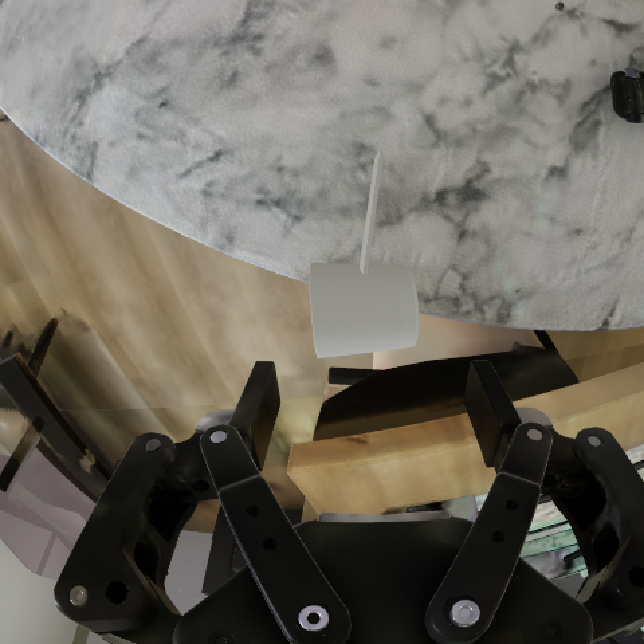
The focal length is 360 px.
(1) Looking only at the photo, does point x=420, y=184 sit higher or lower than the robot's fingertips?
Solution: Higher
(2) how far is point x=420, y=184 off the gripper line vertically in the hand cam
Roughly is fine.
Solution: Up: 0.07 metres
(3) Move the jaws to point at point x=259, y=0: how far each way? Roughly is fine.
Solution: Left: 0.05 metres and up: 0.16 metres
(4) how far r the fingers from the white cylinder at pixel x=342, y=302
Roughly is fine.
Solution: Approximately 0.04 metres
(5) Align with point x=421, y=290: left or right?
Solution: Right
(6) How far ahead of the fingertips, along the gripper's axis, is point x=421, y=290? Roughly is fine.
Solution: Approximately 0.07 metres
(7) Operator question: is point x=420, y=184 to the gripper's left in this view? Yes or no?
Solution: No
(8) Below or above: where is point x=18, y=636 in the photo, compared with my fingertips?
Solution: Below
